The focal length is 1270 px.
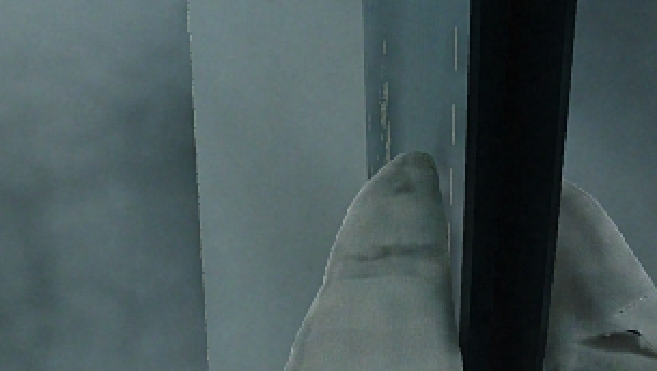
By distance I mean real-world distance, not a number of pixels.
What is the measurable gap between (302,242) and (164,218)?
123 millimetres

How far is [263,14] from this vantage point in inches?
20.58

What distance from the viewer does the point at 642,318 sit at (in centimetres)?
10.0

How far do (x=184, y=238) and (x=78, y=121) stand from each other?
4.03 inches

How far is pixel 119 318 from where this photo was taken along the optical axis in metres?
0.68

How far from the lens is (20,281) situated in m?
0.63

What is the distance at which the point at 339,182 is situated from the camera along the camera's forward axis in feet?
1.67

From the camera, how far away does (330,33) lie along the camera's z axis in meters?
0.47

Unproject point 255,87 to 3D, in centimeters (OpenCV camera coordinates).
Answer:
(-3.2, -4.3, 55.3)

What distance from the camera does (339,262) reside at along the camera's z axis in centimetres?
10.6

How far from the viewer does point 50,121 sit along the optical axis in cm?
58.9

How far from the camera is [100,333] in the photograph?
2.218ft

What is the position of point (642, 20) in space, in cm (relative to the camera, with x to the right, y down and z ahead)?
(8.0, -4.2, 32.1)

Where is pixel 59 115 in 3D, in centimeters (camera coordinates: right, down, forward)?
(-12.5, -3.2, 59.0)
